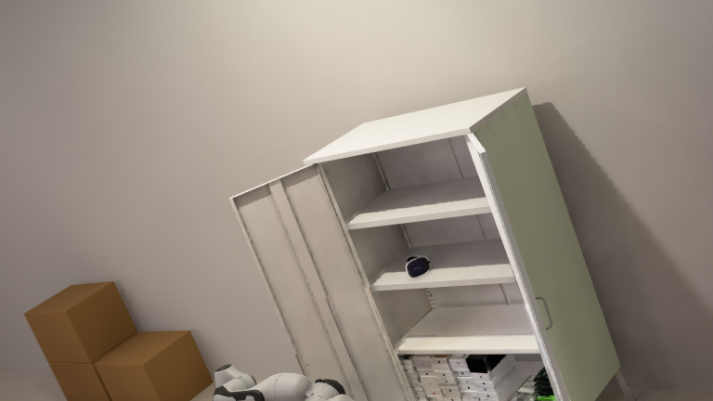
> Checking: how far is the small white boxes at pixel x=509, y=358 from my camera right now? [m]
3.85
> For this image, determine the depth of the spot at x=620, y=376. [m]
3.81
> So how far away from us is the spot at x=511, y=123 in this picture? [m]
3.44
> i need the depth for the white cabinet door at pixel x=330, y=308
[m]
3.91
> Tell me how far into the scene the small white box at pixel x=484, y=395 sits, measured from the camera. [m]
3.83
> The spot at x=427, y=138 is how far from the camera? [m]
3.38
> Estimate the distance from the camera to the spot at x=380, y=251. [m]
4.07
